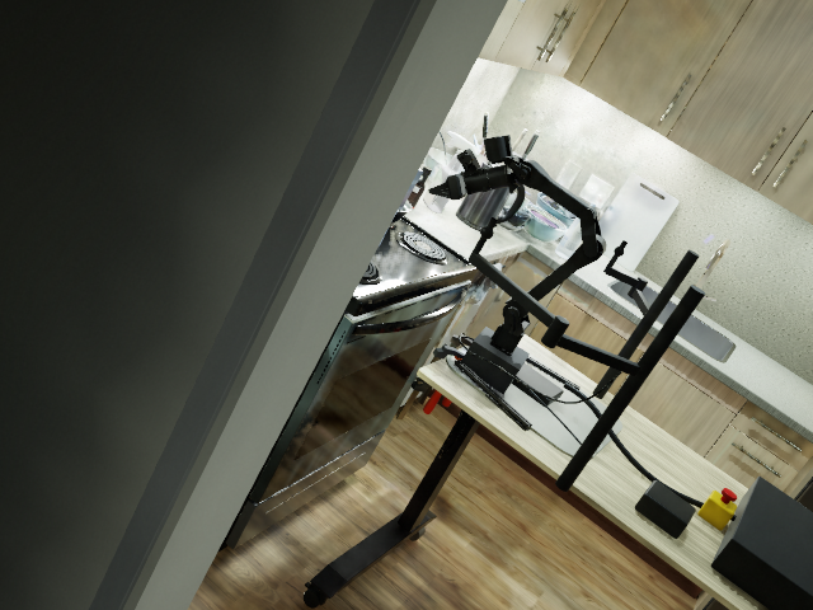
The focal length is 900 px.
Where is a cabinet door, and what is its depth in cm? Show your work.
Position in the image: (643, 59)
Edge pixels: (618, 15), (708, 69)
Size in the image = √((708 − 618)² + (69 − 15)²) = 105 px
Actual size ≈ 41.9 cm
Depth = focal length × actual size ÷ size in the image = 900 × 41.9 ÷ 105 = 359.1 cm
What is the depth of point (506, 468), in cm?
375.9
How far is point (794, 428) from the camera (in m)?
3.24
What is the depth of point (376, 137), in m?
0.96
